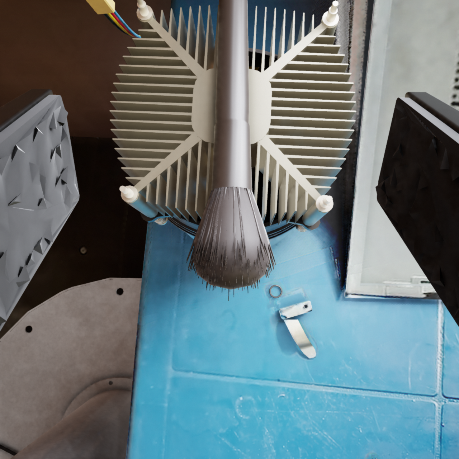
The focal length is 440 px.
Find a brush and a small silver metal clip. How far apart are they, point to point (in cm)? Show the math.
Brush: at (240, 251), depth ≈ 14.0 cm
Small silver metal clip: at (310, 351), depth ≈ 29.4 cm
Difference across the image ≈ 8.9 cm
Depth difference = 29.4 − 14.0 = 15.4 cm
Total distance = √(difference across the image² + depth difference²) = √(8.9² + 15.4²) = 17.8 cm
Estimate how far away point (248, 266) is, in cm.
14.1
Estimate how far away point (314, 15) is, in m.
0.325
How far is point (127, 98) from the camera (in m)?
0.176
